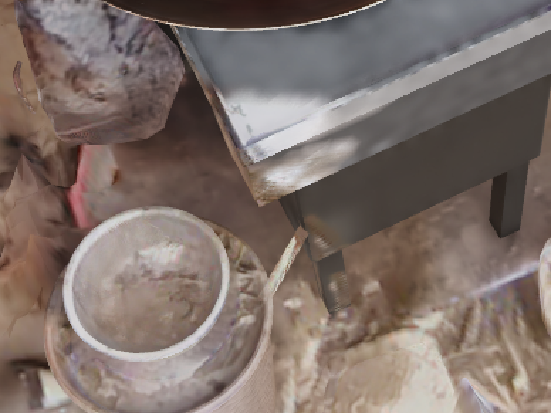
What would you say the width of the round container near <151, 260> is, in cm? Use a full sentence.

Edge to edge, the round container near <151, 260> spans about 19 centimeters.

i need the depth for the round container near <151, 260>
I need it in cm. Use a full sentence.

From where the picture was taken, the round container near <151, 260> is about 145 centimeters away.

